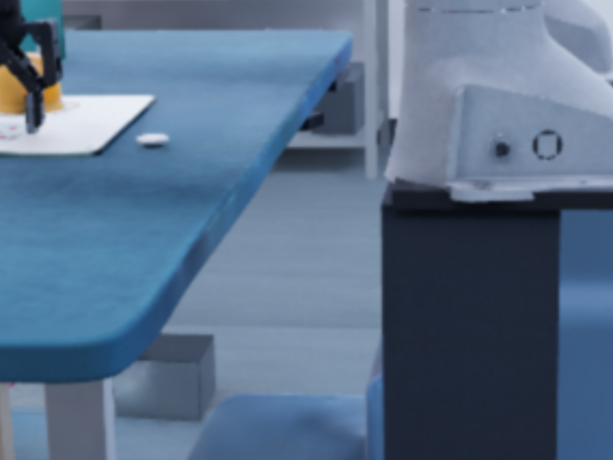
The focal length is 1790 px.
pixel (519, 24) depth: 1.4 m
lens-to-pixel (404, 391) distance: 1.4 m
pixel (460, 288)-to-pixel (152, 366) depth gap: 1.7 m
